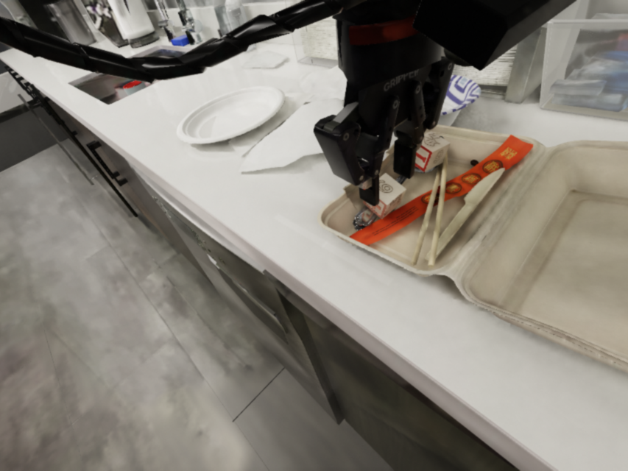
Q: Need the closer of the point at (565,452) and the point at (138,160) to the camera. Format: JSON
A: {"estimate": "point at (565,452)"}
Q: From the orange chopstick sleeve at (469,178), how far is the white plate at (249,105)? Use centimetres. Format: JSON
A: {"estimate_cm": 49.2}
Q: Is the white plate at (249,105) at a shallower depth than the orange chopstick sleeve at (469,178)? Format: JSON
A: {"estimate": false}
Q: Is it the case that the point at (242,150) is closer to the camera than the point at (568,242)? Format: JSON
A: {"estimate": false}
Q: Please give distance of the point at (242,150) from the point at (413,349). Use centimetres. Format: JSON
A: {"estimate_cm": 42.1}
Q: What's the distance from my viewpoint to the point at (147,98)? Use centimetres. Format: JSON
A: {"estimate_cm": 85.9}
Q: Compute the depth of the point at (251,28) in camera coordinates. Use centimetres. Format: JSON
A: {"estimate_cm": 15.2}
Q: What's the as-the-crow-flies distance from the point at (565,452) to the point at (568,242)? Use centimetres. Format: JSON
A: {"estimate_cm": 17.6}
